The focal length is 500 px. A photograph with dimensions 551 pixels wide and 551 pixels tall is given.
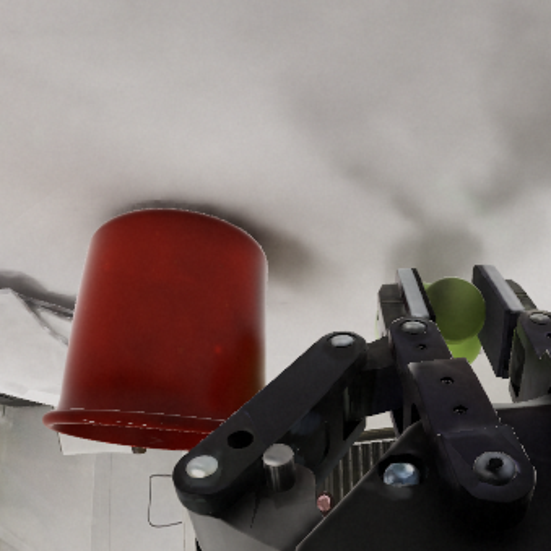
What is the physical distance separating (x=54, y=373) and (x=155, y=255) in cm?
23.5

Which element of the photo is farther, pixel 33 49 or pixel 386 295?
pixel 386 295

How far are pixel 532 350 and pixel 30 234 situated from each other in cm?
20.3

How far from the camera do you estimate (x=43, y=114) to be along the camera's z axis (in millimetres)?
140

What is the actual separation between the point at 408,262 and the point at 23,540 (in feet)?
6.040

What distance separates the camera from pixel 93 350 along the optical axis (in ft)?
0.532

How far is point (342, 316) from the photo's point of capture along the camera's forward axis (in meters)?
0.293

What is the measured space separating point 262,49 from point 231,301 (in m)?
0.090

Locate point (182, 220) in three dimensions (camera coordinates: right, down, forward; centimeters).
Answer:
(-3.4, -2.0, 18.1)

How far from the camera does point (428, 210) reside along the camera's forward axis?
0.185 metres

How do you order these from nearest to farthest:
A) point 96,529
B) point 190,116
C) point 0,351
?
point 190,116 → point 0,351 → point 96,529

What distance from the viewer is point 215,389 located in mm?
162

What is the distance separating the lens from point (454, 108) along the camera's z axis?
0.133 meters

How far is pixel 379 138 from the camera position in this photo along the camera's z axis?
0.148 metres

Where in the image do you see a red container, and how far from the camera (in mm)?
[155,319], 163 mm

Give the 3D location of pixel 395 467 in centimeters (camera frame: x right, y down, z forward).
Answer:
(1.9, 3.2, 7.8)

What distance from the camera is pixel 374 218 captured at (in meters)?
0.192

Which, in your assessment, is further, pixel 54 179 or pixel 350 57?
pixel 54 179
